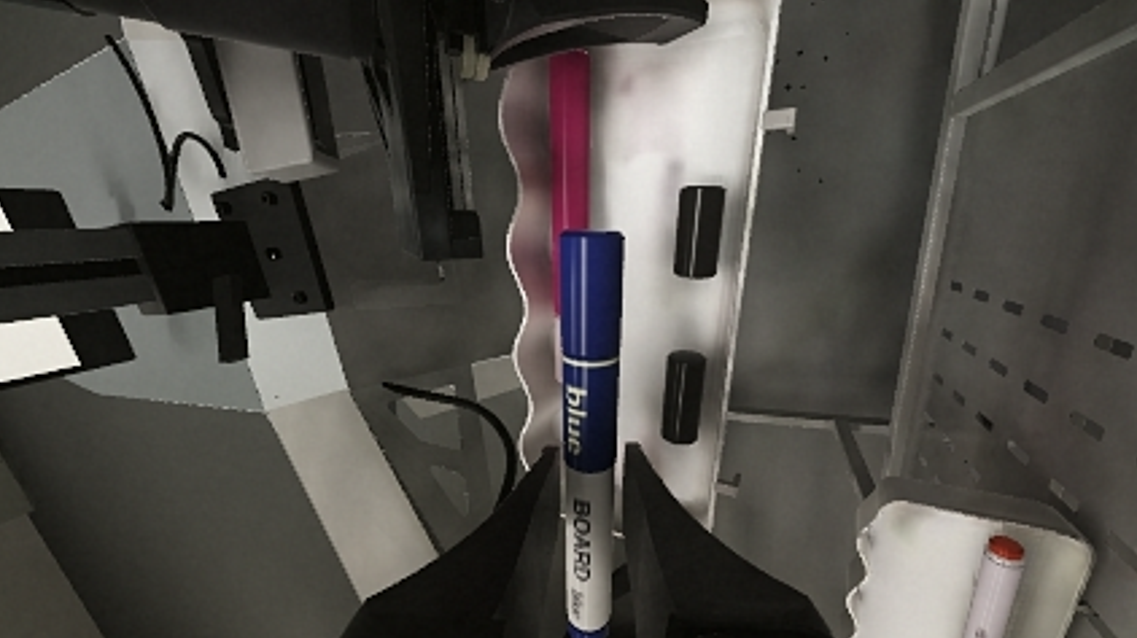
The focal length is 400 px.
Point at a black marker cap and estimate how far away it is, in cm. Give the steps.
Position in the image: (696, 211)
Edge pixels: (694, 279), (703, 185)
Span in the image = sqrt((703 - 694)^2 + (279 - 185)^2) = 94 px
Actual span: about 3.0 cm
Depth = focal length * actual span / span in the image = 400 * 3.0 / 94 = 12.8 cm
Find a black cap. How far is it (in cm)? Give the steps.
Position in the image: (685, 394)
Edge pixels: (679, 446), (687, 350)
Span in the image = sqrt((687 - 679)^2 + (446 - 350)^2) = 96 px
Actual span: about 4.0 cm
Depth = focal length * actual span / span in the image = 400 * 4.0 / 96 = 16.7 cm
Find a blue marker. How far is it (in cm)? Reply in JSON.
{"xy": [594, 453], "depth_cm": 11.1}
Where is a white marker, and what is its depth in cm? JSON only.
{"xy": [984, 620], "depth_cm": 22.1}
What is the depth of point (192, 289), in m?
0.238
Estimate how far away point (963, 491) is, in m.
0.216
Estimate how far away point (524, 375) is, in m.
0.174
